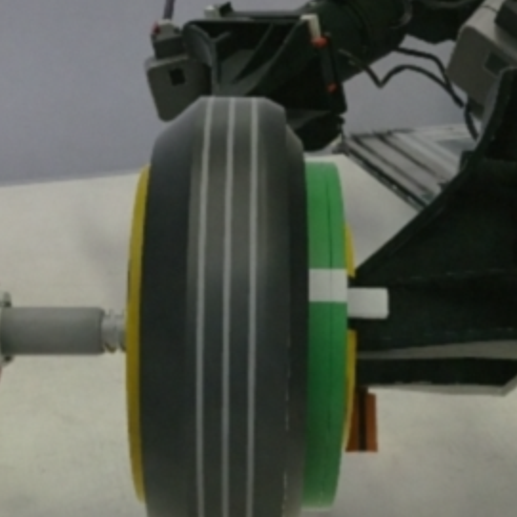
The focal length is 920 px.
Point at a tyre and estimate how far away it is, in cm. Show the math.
Pixel: (216, 239)
Endpoints: (139, 335), (309, 335)
Span in pixels = 309 − 139 = 170 px
Physical span ≈ 4.8 cm
Depth = focal length × physical span / span in pixels = 920 × 4.8 / 170 = 26.0 cm
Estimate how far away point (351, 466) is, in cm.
49.1
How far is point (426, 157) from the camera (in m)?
0.962
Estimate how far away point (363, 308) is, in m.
0.288
